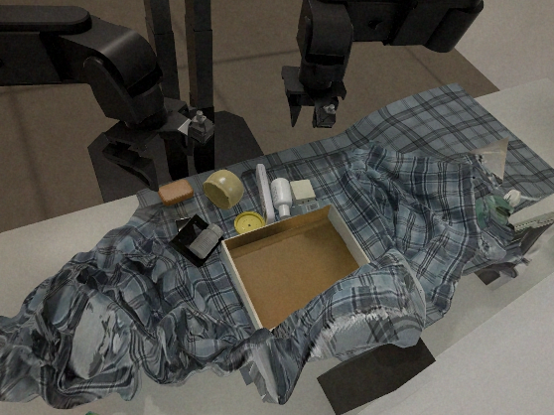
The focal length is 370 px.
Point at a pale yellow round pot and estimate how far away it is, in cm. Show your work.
Position in the image: (224, 189)
Edges: (210, 175), (237, 202)
Size in the image = sqrt((237 - 210)**2 + (202 - 175)**2) = 38 px
Real size ~ 7.2 cm
Depth = focal length * real size / size in the image = 370 * 7.2 / 38 = 70.1 cm
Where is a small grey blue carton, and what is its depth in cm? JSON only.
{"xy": [301, 207], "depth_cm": 72.0}
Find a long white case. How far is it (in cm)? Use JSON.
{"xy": [268, 214], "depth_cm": 71.8}
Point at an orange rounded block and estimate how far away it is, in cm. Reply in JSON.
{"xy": [169, 199], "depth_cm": 71.3}
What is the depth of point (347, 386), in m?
0.528
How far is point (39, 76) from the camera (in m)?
0.445
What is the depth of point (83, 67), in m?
0.437
